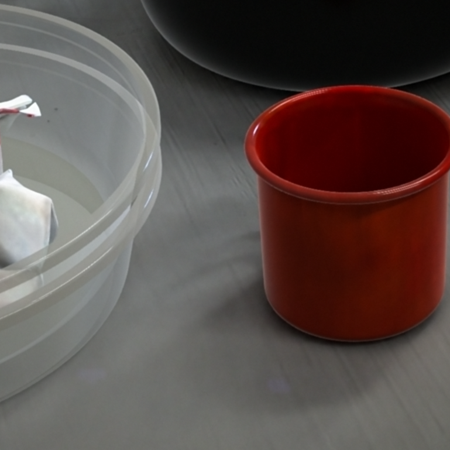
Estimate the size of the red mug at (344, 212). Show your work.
Actual size ≈ 11.4 cm
Endpoints: (330, 339), (359, 85)
Apparent size = sqrt((359 - 330)^2 + (339 - 85)^2) = 256 px
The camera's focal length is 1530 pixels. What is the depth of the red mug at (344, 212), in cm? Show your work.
Distance from the camera = focal length * actual size / apparent size = 1530 * 11.4 / 256 = 68.1 cm
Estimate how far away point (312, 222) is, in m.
0.626
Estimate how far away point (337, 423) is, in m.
0.618
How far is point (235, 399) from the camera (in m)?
0.636
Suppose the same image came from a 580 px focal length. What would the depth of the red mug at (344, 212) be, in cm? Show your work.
Distance from the camera = focal length * actual size / apparent size = 580 * 11.4 / 256 = 25.8 cm
